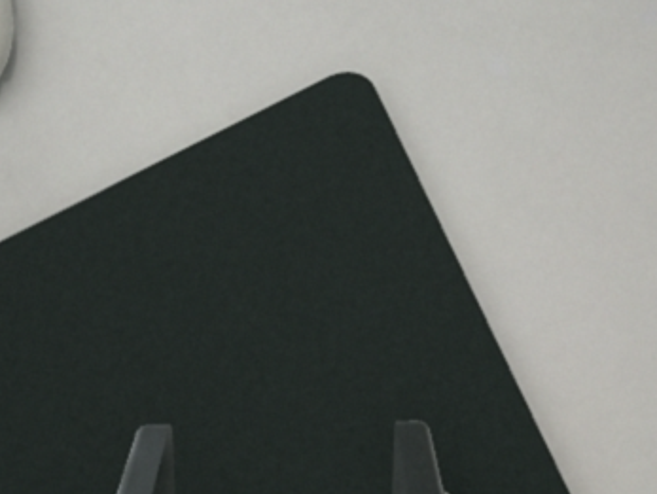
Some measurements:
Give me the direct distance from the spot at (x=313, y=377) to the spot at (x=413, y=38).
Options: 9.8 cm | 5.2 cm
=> 9.8 cm
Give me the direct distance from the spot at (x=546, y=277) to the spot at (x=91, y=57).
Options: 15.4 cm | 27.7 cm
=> 15.4 cm
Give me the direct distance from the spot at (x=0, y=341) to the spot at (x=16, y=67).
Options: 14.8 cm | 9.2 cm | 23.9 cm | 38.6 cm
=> 9.2 cm
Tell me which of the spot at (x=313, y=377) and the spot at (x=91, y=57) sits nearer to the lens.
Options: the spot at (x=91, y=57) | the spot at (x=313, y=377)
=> the spot at (x=313, y=377)
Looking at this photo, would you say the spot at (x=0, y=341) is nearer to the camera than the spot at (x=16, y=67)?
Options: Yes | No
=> Yes
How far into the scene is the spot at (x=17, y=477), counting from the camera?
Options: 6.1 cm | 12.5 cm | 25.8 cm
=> 25.8 cm
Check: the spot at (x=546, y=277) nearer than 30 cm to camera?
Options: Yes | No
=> Yes
